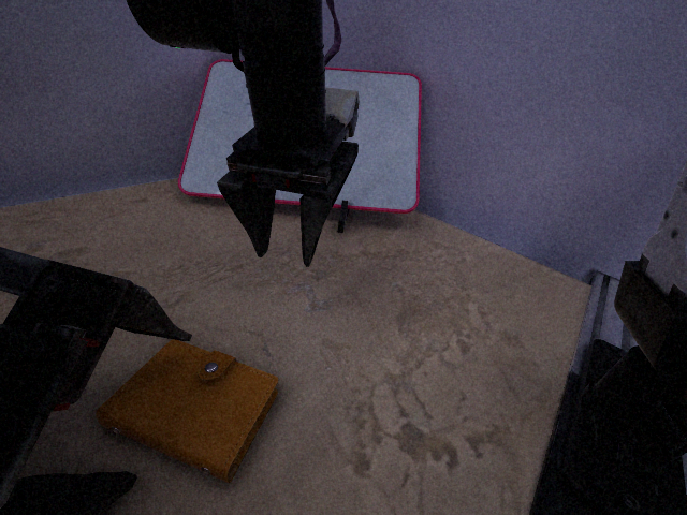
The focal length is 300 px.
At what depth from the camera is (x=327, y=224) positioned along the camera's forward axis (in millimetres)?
528

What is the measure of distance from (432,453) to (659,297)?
19.0cm

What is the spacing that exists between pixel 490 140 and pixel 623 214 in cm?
23.2

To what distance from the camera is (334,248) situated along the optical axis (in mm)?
465

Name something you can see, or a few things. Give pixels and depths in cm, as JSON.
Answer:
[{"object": "card holder", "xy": [183, 383], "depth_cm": 23.3}]

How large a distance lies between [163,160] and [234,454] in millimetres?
617

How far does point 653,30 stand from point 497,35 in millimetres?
191

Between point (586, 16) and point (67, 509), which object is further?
point (586, 16)

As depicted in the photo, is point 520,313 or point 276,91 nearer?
point 276,91

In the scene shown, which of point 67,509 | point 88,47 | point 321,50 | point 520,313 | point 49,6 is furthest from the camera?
point 88,47

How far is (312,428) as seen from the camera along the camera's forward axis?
0.238 metres

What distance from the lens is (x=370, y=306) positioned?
365 millimetres

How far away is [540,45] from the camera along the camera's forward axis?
452mm

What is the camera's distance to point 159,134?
1.958 ft

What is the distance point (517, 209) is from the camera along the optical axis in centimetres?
54.6

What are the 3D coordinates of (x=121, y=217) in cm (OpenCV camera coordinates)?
(-34.2, -6.2, 46.4)

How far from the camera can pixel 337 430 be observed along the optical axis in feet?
0.784

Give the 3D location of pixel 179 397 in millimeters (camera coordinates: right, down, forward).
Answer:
(-122, 104, 224)
